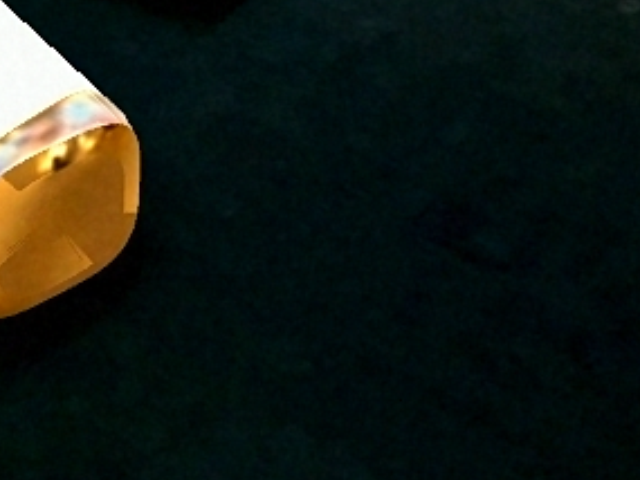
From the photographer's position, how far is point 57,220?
0.536 meters

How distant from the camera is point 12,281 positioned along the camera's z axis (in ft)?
1.753

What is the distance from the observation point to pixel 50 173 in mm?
517

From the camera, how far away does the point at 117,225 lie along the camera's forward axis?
551mm
